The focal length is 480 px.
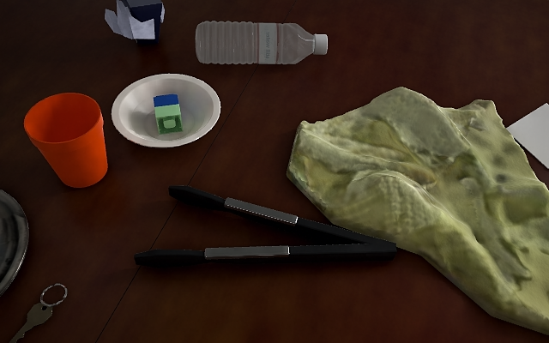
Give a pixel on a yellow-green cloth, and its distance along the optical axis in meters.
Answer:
[421,147], 0.632 meters

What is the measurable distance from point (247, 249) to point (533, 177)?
1.216 feet

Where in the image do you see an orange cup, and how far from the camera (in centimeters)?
[75, 154], 51.8 centimeters

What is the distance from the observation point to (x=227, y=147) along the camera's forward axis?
2.052 feet

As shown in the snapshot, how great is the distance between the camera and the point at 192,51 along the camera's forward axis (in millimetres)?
752

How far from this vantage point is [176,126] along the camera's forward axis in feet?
2.081

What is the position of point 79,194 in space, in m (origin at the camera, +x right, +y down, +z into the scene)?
(-0.229, 0.027, 0.566)

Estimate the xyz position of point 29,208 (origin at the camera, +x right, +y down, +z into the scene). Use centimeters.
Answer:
(-27.9, 4.3, 54.9)

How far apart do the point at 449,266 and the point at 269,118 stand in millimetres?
300

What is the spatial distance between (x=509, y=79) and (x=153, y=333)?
635 mm

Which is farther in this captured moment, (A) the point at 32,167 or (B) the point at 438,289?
(A) the point at 32,167

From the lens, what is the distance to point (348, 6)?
0.858m

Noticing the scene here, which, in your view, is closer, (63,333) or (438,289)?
(63,333)

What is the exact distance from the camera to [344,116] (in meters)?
0.672

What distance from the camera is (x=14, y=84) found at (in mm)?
681

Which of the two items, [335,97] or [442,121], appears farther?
[335,97]

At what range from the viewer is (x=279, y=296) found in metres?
0.497

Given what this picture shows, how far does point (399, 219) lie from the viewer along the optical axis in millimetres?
528

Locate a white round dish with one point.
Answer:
[128,113]

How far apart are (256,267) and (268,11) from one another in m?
0.496

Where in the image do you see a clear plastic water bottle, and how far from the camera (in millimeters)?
(245, 48), 693 millimeters
